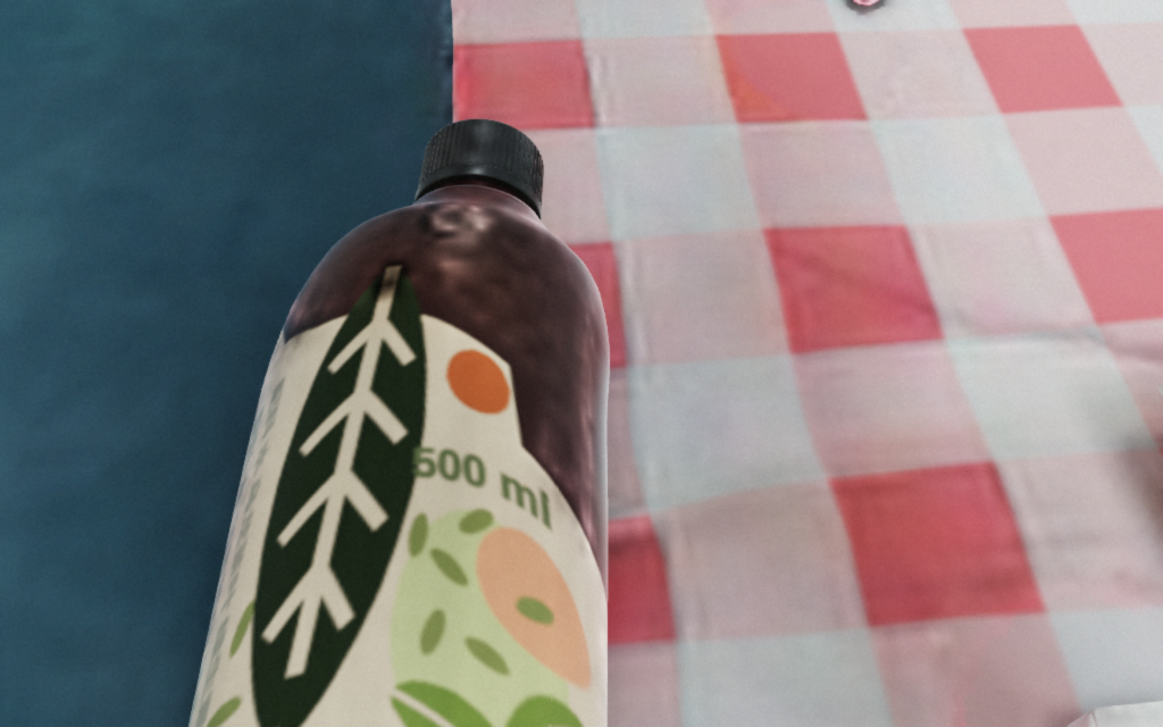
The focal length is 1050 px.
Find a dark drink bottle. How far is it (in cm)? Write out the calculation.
Location: (398, 384)
Edges: (246, 453), (607, 455)
Size in the image = sqrt((607 - 246)**2 + (455 - 453)**2) = 361 px
Actual size ~ 6.3 cm
Depth = focal length * actual size / size in the image = 1050 * 6.3 / 361 = 18.3 cm
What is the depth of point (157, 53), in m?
0.313
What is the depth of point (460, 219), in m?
0.197
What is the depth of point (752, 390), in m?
0.257
